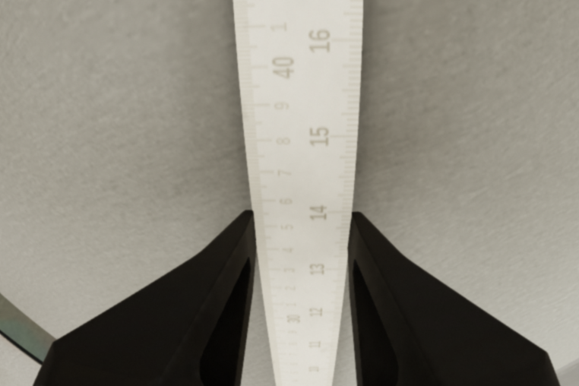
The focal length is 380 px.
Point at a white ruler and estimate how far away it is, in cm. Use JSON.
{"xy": [297, 7], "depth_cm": 8.1}
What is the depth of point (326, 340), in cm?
14.5
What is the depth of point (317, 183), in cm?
10.4
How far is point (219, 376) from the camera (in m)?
0.083
